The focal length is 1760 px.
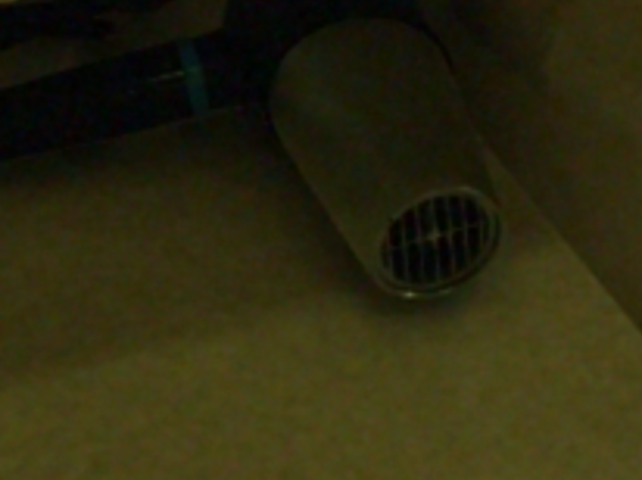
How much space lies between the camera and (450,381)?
60.9 centimetres

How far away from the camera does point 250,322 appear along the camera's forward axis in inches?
24.91

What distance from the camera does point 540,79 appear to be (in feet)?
2.147

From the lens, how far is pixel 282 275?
653 millimetres

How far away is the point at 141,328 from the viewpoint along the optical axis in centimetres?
63.0

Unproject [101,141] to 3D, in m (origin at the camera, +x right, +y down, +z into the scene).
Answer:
(-0.089, -0.040, 0.718)

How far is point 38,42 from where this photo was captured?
776 millimetres

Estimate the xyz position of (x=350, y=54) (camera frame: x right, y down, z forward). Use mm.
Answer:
(11, -68, 642)

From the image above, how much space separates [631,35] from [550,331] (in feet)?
0.372

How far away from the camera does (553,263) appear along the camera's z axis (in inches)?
25.92

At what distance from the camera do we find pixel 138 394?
23.81 inches

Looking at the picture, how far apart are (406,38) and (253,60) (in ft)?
0.210

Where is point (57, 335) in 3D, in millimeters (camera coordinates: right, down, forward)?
(-92, 33, 628)

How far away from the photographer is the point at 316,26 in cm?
65.6

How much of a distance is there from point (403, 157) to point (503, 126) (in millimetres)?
102
